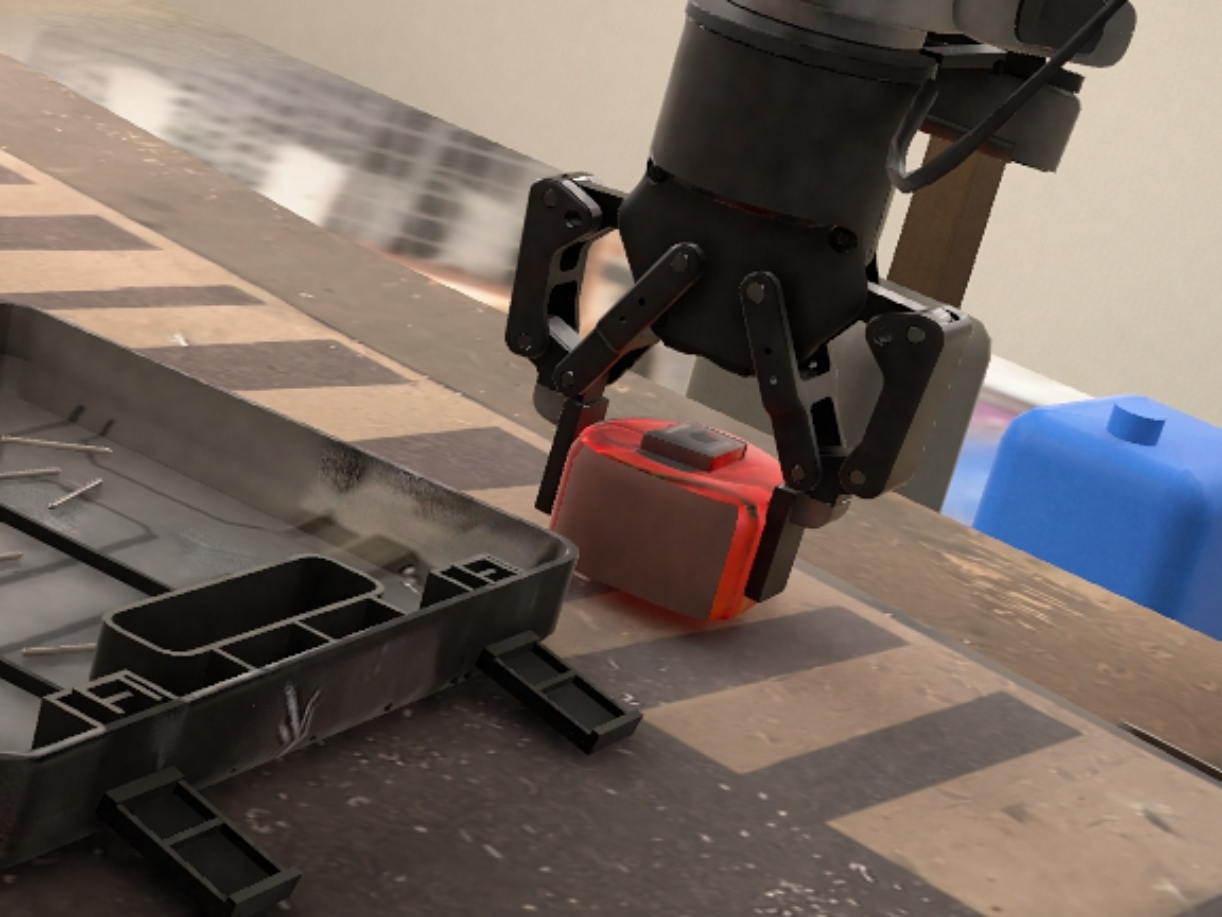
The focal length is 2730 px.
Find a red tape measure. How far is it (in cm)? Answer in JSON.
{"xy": [682, 523], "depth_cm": 82.8}
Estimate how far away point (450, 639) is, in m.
0.734
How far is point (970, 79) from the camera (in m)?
0.858
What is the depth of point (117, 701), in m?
0.622
